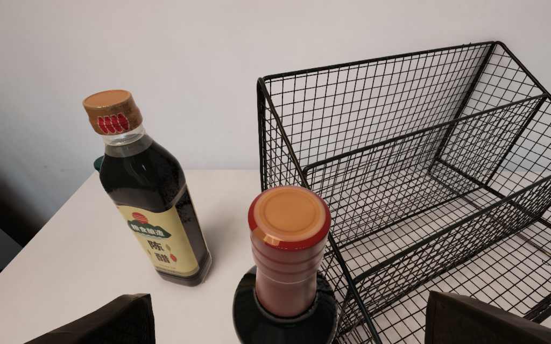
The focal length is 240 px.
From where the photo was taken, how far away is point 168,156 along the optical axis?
0.21 m

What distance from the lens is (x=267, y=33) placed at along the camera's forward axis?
0.34 m

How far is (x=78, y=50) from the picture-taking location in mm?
355

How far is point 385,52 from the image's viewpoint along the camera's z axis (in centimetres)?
35.2

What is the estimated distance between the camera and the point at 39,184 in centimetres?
53.1

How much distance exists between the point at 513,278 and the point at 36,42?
73.4 centimetres

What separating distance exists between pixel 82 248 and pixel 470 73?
2.087 feet

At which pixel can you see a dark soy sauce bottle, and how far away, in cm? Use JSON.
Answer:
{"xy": [302, 219], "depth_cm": 8.8}

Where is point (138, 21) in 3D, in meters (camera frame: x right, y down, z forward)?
(-0.186, -0.204, 0.331)

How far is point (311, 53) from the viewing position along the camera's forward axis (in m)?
0.35

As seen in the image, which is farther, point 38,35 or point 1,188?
point 1,188

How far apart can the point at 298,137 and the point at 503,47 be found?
30.9 cm

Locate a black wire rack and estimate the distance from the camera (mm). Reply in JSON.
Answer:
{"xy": [536, 316], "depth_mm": 178}

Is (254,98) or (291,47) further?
(254,98)

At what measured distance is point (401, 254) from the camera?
0.581 feet

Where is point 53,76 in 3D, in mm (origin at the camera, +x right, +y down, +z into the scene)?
(-346, -150, 379)

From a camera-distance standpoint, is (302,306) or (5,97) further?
(5,97)

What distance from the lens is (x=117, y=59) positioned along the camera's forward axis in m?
0.36

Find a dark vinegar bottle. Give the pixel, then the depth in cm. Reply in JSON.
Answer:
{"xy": [176, 239], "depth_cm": 24.6}

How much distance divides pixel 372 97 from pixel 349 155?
24.0 cm
